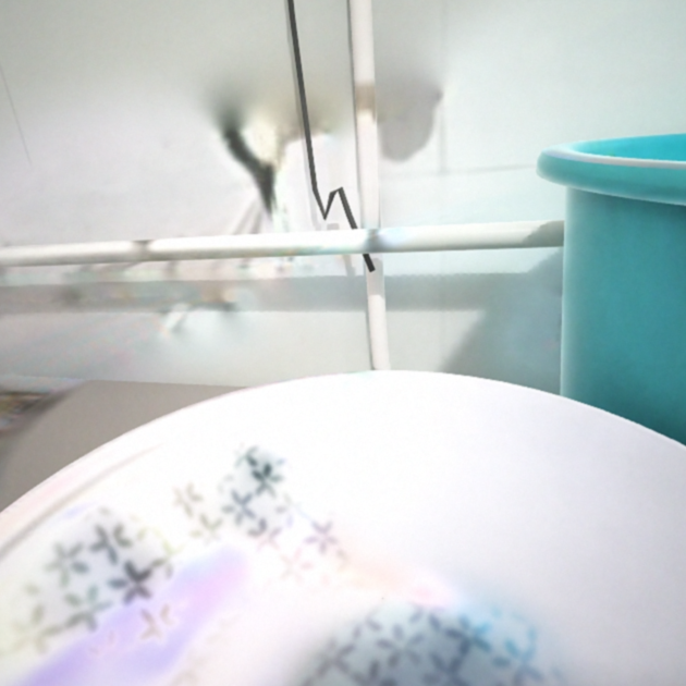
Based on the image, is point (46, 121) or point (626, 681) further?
point (46, 121)

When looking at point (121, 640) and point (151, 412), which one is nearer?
point (121, 640)

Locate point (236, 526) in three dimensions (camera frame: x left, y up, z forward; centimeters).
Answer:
(4.4, -7.7, 19.7)

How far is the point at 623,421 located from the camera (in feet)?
0.588

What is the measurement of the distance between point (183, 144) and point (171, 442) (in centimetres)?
38.6

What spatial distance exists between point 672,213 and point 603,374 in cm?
8.3

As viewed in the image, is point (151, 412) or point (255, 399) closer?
point (255, 399)

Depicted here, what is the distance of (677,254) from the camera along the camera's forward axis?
16.7 cm

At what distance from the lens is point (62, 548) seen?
0.160 m

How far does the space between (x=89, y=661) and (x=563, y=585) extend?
158mm

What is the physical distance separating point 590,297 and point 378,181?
0.904ft

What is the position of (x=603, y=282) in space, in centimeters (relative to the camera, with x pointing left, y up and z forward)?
(-11.5, 2.7, 20.8)

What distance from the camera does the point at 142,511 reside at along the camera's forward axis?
0.603 feet

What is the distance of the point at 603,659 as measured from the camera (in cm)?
14.6

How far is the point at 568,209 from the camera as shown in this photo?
24.2 cm

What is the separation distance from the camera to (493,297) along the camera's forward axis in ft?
1.579

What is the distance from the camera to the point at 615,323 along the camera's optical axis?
8.09 inches
